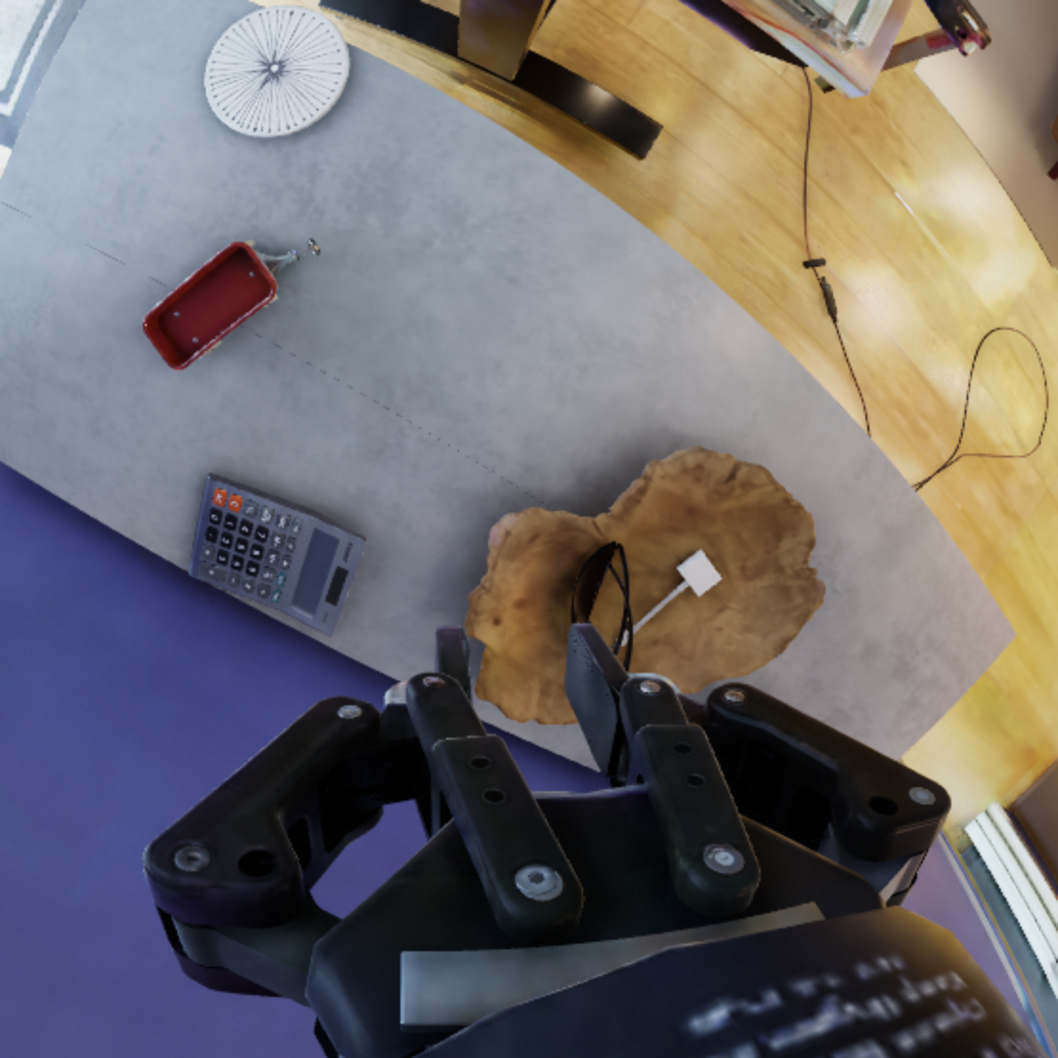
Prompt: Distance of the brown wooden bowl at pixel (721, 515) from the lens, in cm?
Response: 46.7 cm

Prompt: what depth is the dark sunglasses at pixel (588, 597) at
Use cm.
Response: 47.6 cm

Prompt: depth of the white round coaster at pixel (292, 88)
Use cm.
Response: 33.9 cm

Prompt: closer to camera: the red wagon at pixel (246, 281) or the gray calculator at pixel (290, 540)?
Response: the red wagon

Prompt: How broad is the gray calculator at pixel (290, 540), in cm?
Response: 14.0 cm

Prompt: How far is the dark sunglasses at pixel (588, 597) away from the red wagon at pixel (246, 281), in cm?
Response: 34.5 cm

